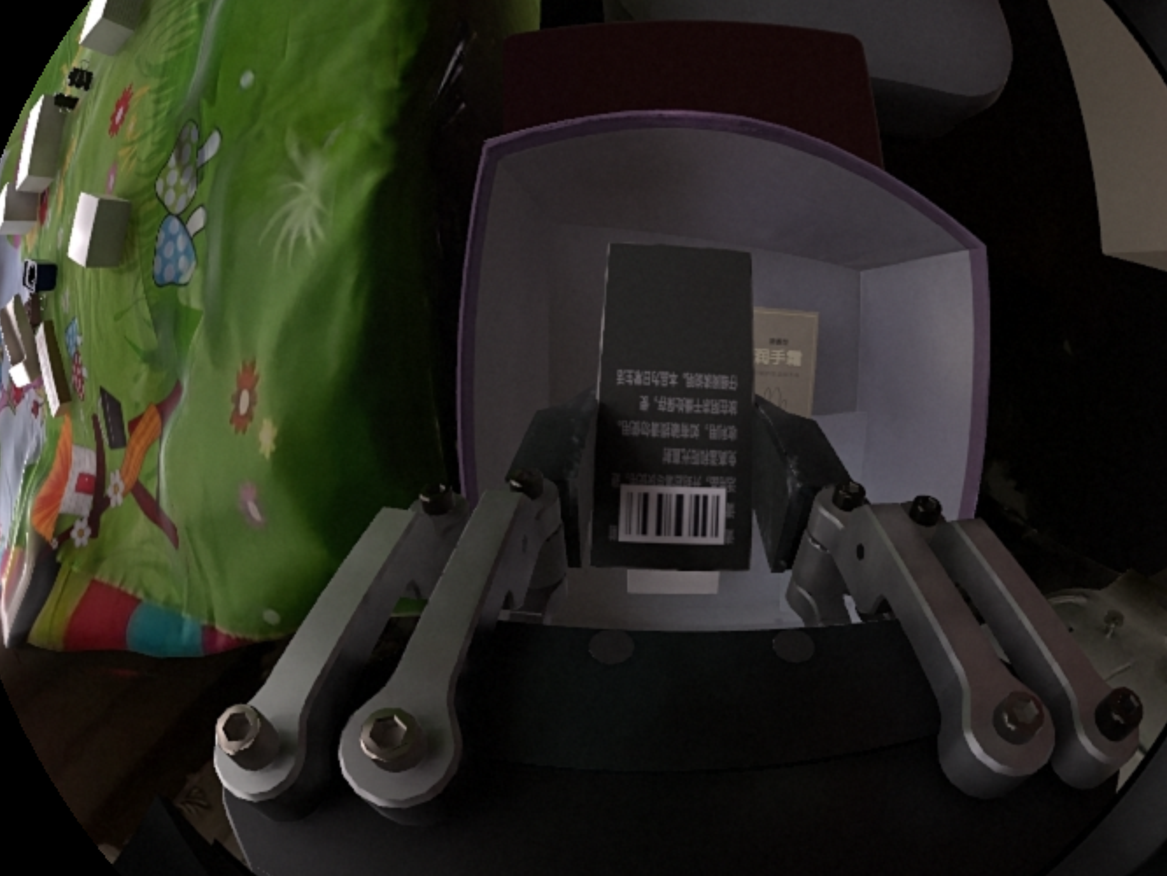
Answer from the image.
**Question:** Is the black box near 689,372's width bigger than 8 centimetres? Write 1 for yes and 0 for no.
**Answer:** 0

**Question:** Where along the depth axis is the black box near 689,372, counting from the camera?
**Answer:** 11.1 centimetres

